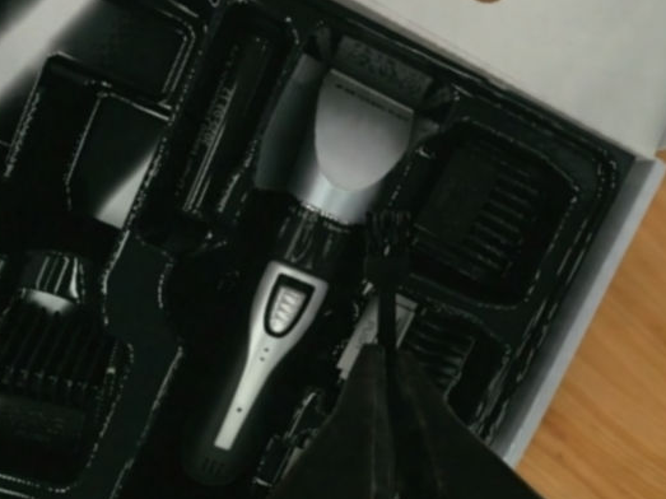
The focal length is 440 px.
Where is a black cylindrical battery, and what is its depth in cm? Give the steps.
Pixel: (242, 84)
Opposite edges: (190, 216), (266, 34)
Size in the image = √((266 - 190)² + (216 - 34)²) = 197 px
Real size ≈ 6.7 cm
Distance = focal length · real size / size in the image = 440 · 6.7 / 197 = 15.0 cm
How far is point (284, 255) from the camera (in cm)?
15.8
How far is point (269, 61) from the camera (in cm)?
15.0
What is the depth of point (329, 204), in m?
0.16
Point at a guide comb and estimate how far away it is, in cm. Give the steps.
Pixel: (23, 427)
Opposite edges: (26, 444), (62, 326)
Size in the image = √((62 - 26)² + (444 - 326)²) = 123 px
Real size ≈ 4.7 cm
Distance = focal length · real size / size in the image = 440 · 4.7 / 123 = 16.8 cm
